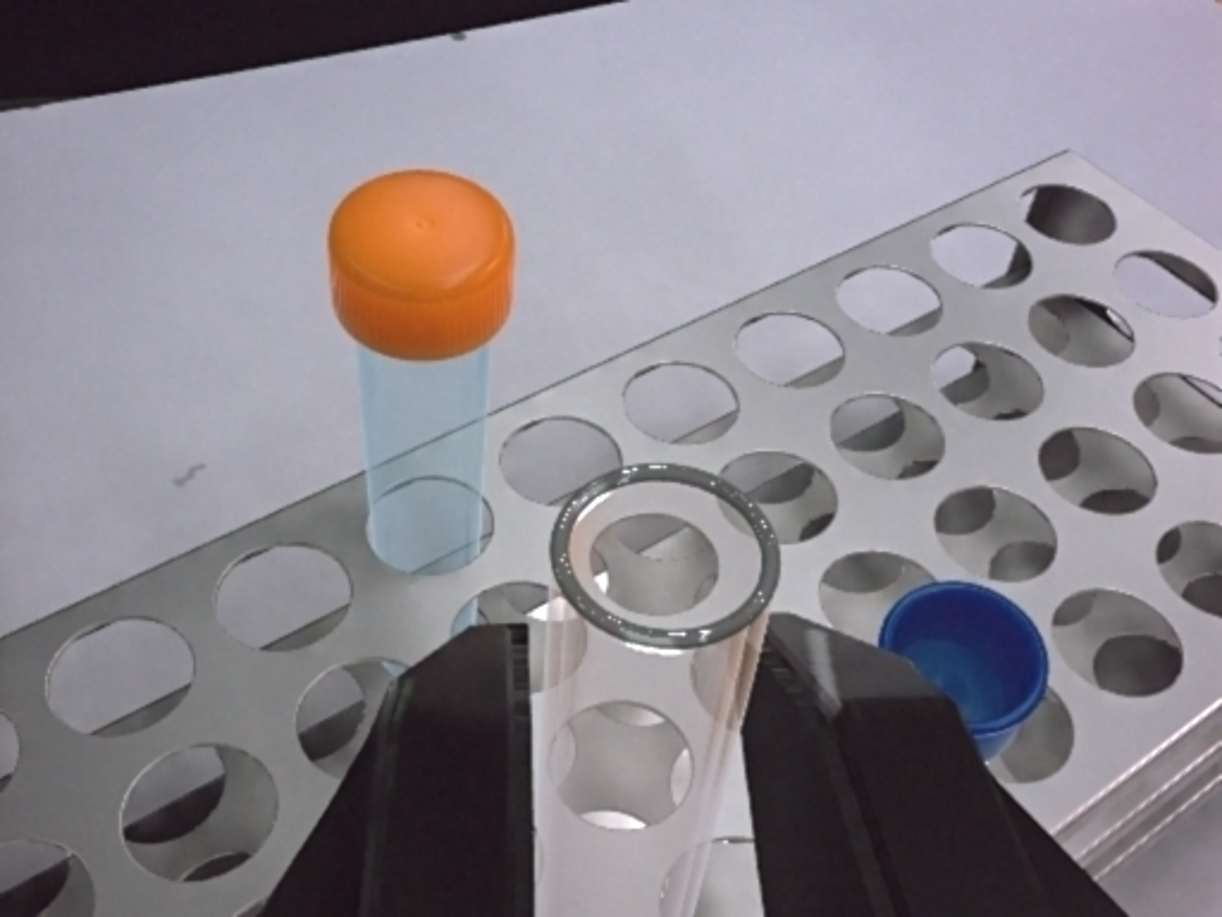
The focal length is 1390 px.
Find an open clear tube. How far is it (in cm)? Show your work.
Position in the image: (710, 564)
Endpoints: (544, 687), (749, 697)
Apparent span = √((749 - 544)² + (697 - 687)²) = 205 px
True span ≈ 1.4 cm
Distance from the camera = focal length · true span / apparent span = 1390 · 1.4 / 205 = 9.5 cm
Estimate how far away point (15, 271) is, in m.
0.342
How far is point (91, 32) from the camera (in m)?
1.191
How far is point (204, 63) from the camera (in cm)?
122.9
